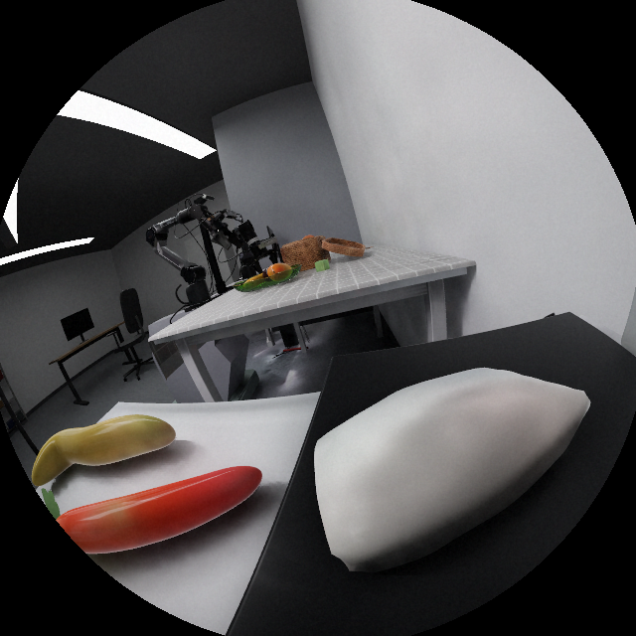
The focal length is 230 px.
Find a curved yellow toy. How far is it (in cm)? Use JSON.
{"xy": [105, 448], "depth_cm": 10.1}
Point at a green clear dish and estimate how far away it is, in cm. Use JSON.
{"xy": [252, 283], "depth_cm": 64.6}
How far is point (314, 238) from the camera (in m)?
0.870
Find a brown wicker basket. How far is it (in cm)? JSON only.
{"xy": [309, 249], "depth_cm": 86.7}
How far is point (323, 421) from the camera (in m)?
0.115
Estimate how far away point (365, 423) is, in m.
0.075
